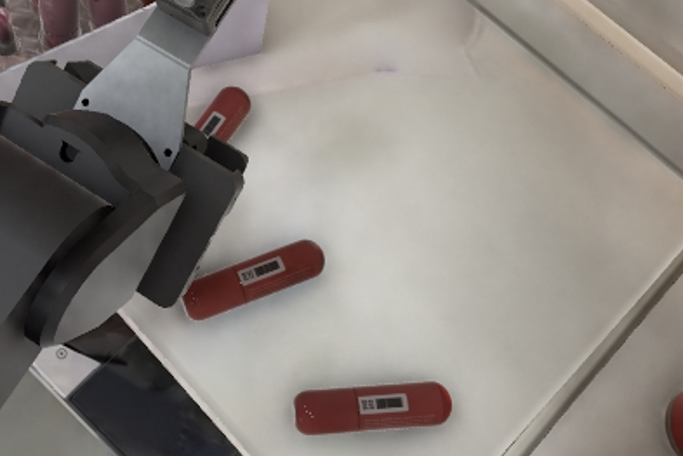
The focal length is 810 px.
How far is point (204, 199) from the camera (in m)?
0.326
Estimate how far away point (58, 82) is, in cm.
33.5
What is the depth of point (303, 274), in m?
0.426
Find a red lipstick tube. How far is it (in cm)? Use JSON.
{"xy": [430, 397], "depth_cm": 39.9}
